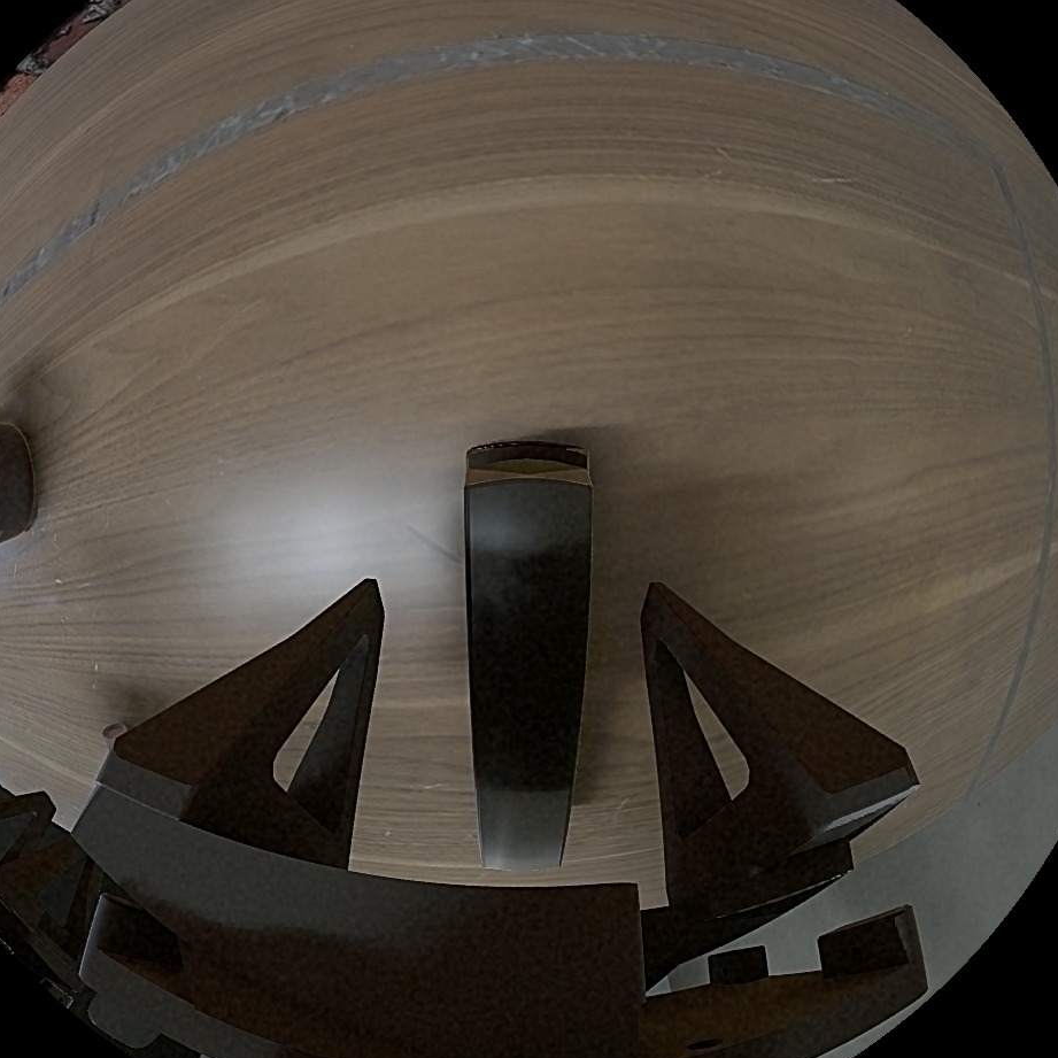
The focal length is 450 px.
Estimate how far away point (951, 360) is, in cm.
12.1
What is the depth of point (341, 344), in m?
0.139
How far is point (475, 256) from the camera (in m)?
0.131
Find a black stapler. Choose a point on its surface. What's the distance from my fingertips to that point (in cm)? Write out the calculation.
Where the fingertips would meet: pixel (513, 600), depth: about 11.3 cm
Black stapler: pixel (529, 572), depth: about 9.7 cm
Ahead = object depth - fingertip depth = 9.7 - 11.3 = -1.6 cm
Right of the fingertips: about 0.3 cm
Down from the fingertips: about -0.9 cm
Straight-line distance = sqrt(ahead^2 + right^2 + down^2) = sqrt((-1.6)^2 + 0.3^2 + (-0.9)^2) = 1.9 cm
